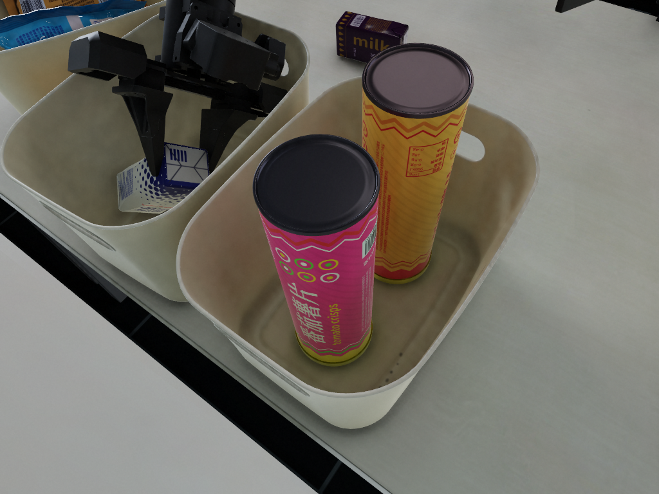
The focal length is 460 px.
What's the grasp width for the pink chip can seen at <326, 264>?
Answer: 0.064 metres
Q: distance between the pink chip can seen at <326, 264> and the orange chip can seen at <414, 146>?
Answer: 0.095 metres
